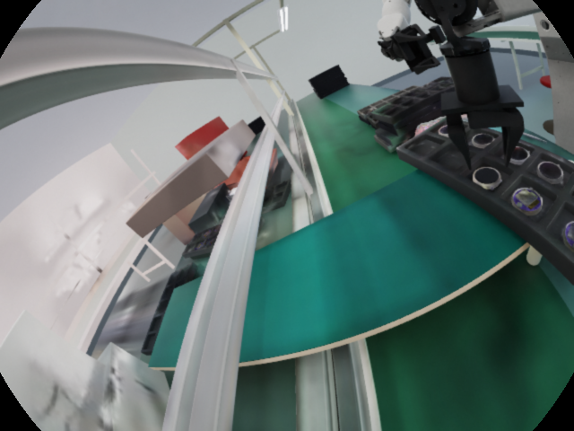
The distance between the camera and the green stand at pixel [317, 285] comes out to 30.1cm.
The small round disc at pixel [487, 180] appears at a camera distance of 21.7cm.
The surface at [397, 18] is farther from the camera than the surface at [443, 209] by 15.9cm.
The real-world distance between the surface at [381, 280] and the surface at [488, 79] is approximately 26.2cm.
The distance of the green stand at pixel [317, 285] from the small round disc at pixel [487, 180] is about 28.2cm.
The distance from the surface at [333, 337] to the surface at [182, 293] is 41.1cm.
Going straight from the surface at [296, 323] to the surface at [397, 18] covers 79.5cm.
